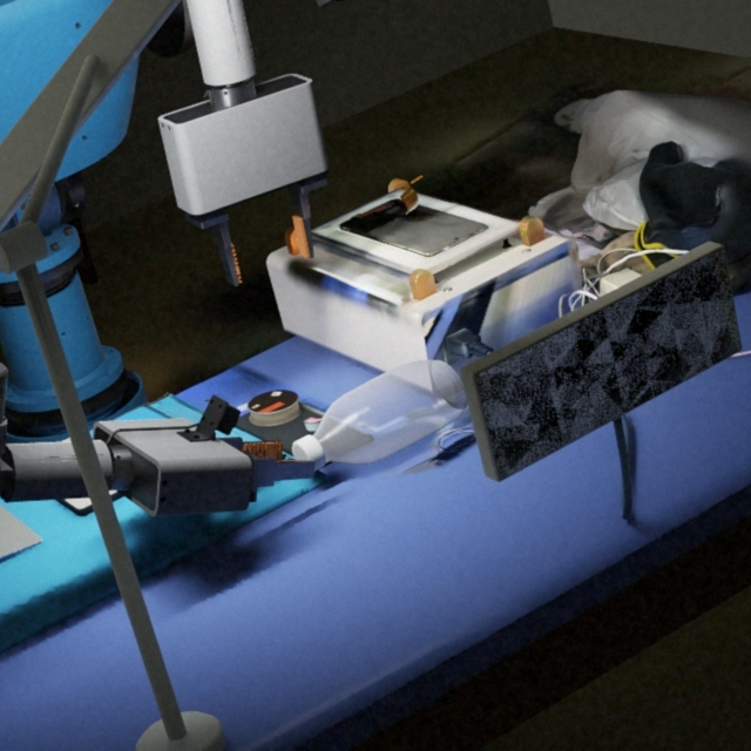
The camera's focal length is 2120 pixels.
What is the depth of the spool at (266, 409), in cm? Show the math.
True size ≈ 4.5 cm
Opposite edges: (250, 413), (297, 403)
Size in pixels = √((297 - 250)² + (413 - 403)²) = 48 px
Distance from the camera = focal length · true size / size in pixels = 2120 · 4.5 / 48 = 198.8 cm
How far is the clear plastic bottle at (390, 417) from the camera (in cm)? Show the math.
True size ≈ 6.8 cm
Opposite edges: (372, 379), (405, 446)
Size in pixels = √((405 - 372)² + (446 - 379)²) = 75 px
Distance from the camera = focal length · true size / size in pixels = 2120 · 6.8 / 75 = 192.2 cm
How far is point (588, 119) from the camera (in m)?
2.210
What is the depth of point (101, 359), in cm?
224.5
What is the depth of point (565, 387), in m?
1.562
